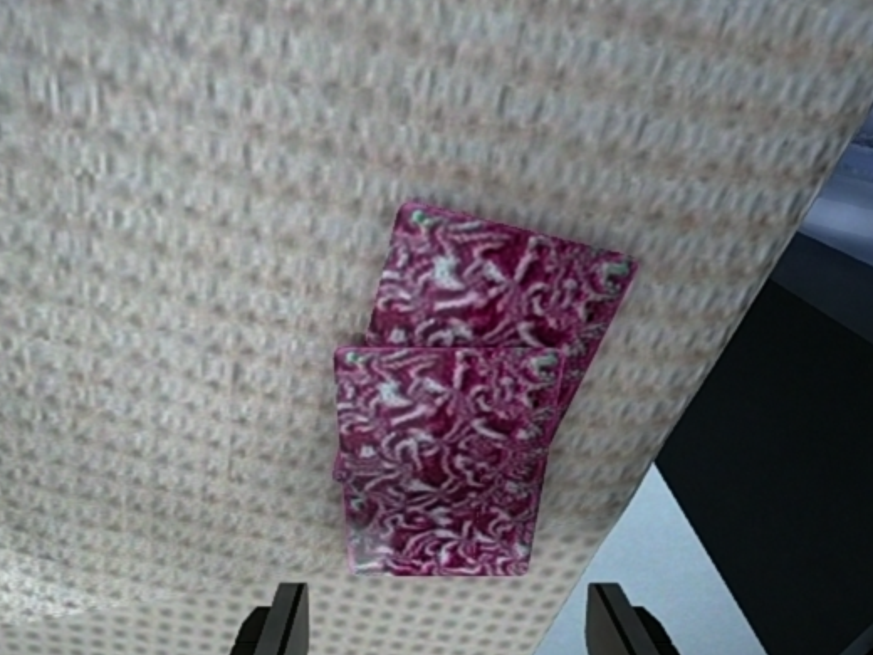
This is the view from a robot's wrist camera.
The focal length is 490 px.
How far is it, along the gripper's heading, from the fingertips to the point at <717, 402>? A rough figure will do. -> 15 cm
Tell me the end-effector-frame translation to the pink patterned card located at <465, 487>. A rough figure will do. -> right by 1 cm, up by 3 cm, forward by 1 cm
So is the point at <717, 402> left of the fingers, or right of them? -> right
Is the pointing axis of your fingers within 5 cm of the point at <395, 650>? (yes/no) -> no
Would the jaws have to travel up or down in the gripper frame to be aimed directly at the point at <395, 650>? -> down
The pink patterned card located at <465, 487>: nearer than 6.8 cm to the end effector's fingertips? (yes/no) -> yes
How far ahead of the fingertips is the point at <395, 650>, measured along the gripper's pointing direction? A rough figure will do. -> 4 cm
